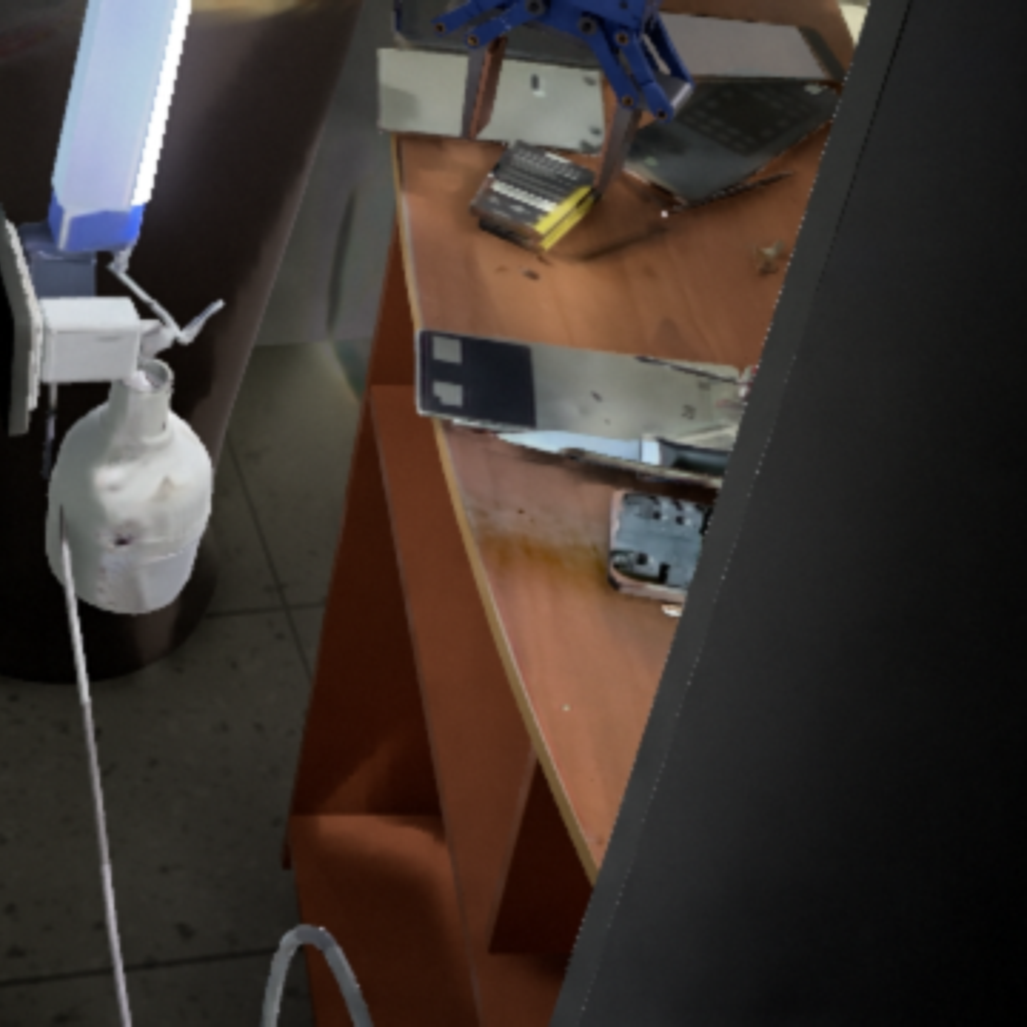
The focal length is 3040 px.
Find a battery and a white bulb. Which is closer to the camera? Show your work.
Battery: at (529, 186), depth ≈ 155.3 cm
White bulb: at (115, 500), depth ≈ 135.0 cm
Depths: 135.0 < 155.3
Closer: white bulb
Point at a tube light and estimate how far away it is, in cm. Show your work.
Position in the image: (104, 104)
Edge pixels: (66, 113), (161, 133)
Size in pixels = sqrt((161 - 66)^2 + (133 - 113)^2) = 97 px
Actual size ≈ 4.2 cm
Distance from the camera = focal length * actual size / size in pixels = 3040 * 4.2 / 97 = 131.6 cm
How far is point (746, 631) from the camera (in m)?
0.698
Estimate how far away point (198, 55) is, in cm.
187.7
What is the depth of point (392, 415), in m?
1.866
